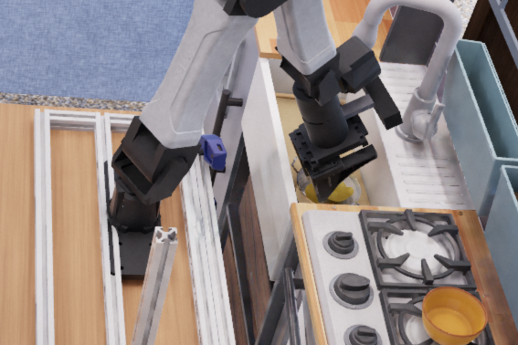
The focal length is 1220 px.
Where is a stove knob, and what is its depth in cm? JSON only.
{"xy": [346, 287], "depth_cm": 154.0}
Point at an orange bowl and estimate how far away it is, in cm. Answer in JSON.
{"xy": [457, 314], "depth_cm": 154.4}
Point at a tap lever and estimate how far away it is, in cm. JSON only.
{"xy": [427, 126], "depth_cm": 176.3}
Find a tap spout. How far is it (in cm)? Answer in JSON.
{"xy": [438, 59], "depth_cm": 172.6}
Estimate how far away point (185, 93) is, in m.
1.428
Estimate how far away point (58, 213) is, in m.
1.565
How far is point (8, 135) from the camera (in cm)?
164.5
